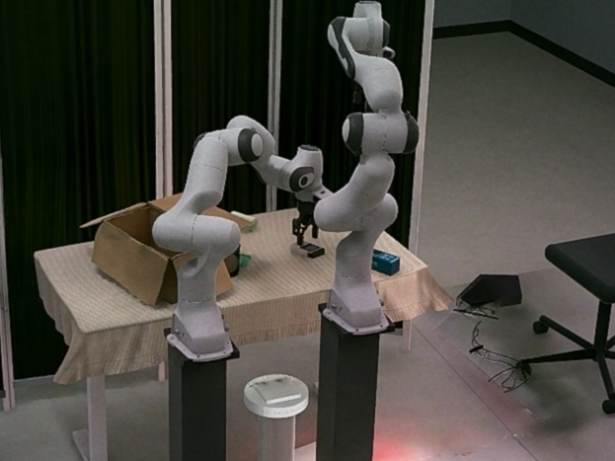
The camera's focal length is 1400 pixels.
Is the point at (82, 324) at a shallower depth than the chair @ (607, 277)? (Y/N)
Y
Which is nearer in depth, the point at (240, 139) or the point at (82, 88)?
the point at (240, 139)
need distance the chair @ (607, 277) to the point at (82, 324)
around 2.05 meters
Depth estimate for the point at (1, 375), please.
around 5.07 meters
how far away is the point at (127, 13) from the camera in this shot
around 4.72 meters
What distance is there between the point at (240, 139) and the point at (1, 375)?
around 1.54 meters
Find the distance between the point at (82, 88) and the point at (356, 62).
around 1.18 meters
